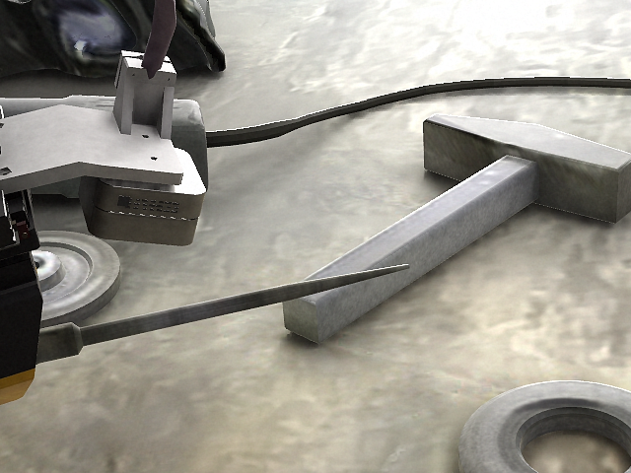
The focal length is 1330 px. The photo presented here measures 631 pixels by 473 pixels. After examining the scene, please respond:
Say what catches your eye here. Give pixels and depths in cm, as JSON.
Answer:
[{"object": "metal hammer", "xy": [586, 186], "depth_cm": 74.7}, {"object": "power tool cord", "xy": [256, 134], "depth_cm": 82.1}]

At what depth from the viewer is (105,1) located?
0.97m

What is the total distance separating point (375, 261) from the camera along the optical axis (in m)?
0.68

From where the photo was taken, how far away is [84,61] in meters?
0.97

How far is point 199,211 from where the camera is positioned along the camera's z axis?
50.6cm

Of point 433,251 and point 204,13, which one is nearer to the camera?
point 433,251

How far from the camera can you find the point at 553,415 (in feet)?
1.92

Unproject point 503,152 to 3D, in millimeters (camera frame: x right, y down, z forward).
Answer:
(108, -49, 769)

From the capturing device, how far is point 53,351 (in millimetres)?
543

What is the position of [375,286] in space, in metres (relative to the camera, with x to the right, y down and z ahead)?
(0.030, 0.025, 0.677)

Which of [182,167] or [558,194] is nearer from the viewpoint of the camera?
[182,167]

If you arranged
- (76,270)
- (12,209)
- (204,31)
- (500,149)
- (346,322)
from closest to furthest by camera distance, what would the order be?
(12,209) → (346,322) → (76,270) → (500,149) → (204,31)

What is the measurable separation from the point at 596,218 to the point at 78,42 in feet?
1.38

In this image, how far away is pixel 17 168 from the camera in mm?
485

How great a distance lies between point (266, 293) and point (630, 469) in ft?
0.55

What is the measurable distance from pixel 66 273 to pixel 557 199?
0.914 feet

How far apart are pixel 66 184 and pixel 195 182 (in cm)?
30.2

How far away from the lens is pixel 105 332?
21.63 inches
